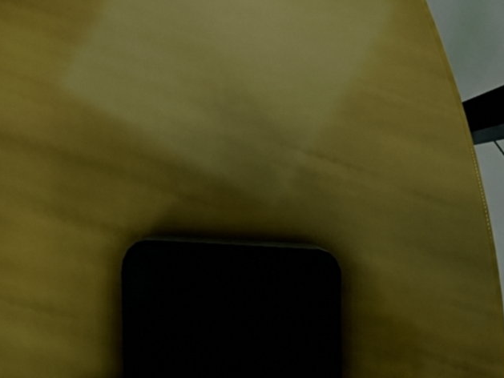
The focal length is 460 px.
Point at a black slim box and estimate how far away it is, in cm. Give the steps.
Position in the image: (259, 359)
Edges: (123, 375), (342, 373)
Size in pixels = √((342 - 123)² + (375 - 373)²) = 219 px
Real size ≈ 4.6 cm
Depth = focal length · real size / size in pixels = 460 · 4.6 / 219 = 9.7 cm
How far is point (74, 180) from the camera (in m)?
0.111
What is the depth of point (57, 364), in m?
0.112
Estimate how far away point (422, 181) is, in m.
0.117
